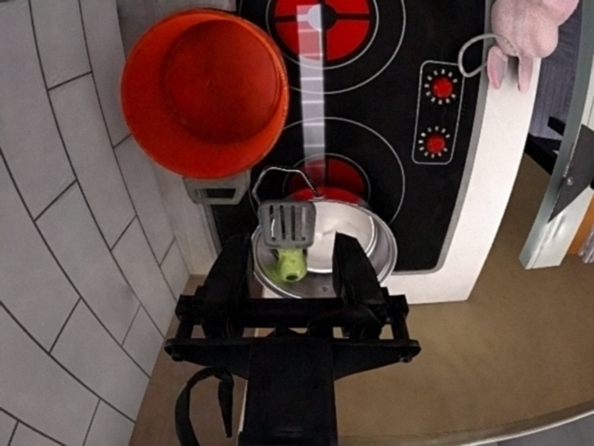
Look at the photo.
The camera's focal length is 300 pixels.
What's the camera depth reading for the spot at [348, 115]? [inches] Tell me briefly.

Maybe 6.7 inches.

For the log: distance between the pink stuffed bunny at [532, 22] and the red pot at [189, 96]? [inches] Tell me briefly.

Roughly 7.8 inches in a straight line.

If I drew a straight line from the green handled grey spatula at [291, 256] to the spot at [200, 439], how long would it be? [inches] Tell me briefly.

Roughly 5.4 inches in a straight line.

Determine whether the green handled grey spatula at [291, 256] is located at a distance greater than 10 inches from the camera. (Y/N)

N

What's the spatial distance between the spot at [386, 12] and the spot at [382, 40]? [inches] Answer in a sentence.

My estimate is 0.6 inches.

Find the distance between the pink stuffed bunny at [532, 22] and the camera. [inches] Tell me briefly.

Roughly 3.9 inches from the viewpoint.

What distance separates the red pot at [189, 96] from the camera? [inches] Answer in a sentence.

It's 6.4 inches away.

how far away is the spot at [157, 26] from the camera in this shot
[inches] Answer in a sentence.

Its depth is about 4.1 inches.

